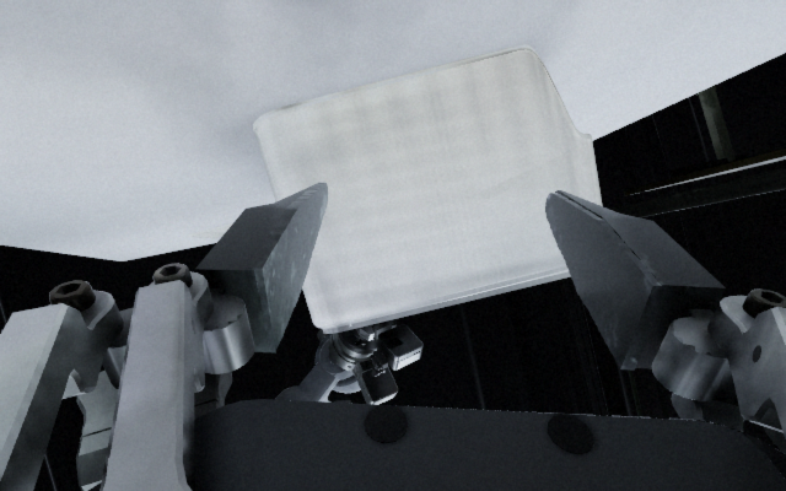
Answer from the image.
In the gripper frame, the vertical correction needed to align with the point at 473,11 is two inches up.
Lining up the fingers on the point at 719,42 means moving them six inches to the right and one inch up.
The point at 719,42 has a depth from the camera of eight inches.
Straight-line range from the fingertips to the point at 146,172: six inches.
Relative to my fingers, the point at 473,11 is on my right.
